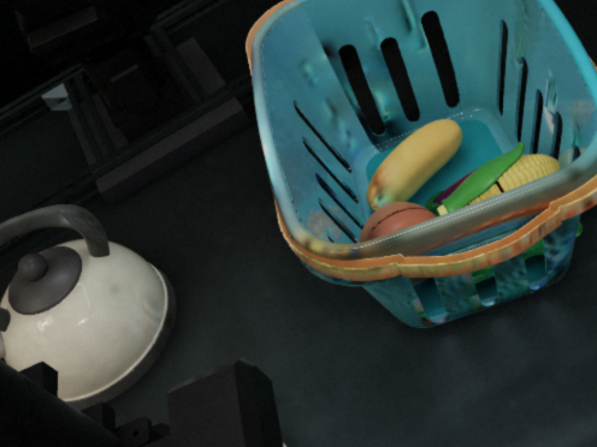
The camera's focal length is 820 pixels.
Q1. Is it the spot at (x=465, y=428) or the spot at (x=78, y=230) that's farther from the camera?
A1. spot at (x=78, y=230)

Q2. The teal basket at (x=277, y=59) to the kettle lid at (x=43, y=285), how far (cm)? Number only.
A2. 22

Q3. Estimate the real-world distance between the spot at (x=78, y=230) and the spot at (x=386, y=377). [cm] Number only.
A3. 23

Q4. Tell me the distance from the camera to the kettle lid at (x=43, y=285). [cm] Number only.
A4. 55

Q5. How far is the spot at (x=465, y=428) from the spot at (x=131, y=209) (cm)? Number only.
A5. 35

